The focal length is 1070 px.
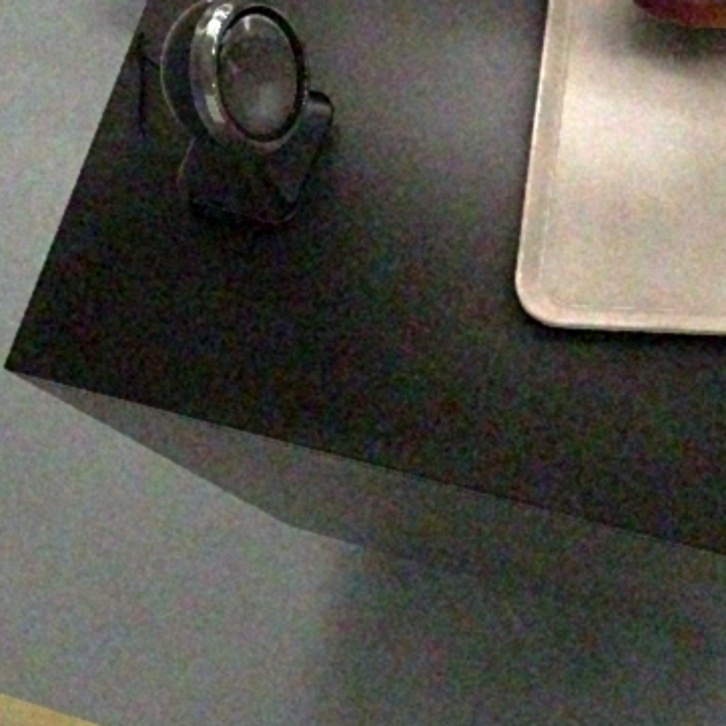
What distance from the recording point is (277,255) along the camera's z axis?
752 millimetres

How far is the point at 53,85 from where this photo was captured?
1.912 m

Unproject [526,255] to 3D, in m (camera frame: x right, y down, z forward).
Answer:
(0.106, -0.069, 0.691)

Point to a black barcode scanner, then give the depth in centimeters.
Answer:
(235, 101), 66.7 centimeters

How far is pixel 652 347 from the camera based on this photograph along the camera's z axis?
661 mm

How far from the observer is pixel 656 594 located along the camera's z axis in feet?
2.939

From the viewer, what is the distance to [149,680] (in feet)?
5.006

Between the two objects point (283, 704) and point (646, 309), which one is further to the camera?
point (283, 704)

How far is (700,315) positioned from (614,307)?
0.054 metres

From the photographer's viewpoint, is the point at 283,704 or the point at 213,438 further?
the point at 283,704

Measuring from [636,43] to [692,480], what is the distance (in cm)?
30.4

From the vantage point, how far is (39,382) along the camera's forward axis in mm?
792

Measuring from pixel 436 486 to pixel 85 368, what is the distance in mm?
262

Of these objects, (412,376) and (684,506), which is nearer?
(684,506)

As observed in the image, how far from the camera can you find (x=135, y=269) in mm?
778

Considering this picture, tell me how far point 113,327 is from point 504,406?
0.285m

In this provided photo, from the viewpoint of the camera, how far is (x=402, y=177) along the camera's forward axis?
746mm

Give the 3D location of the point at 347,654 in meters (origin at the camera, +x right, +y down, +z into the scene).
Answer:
(-0.021, 0.403, 1.462)
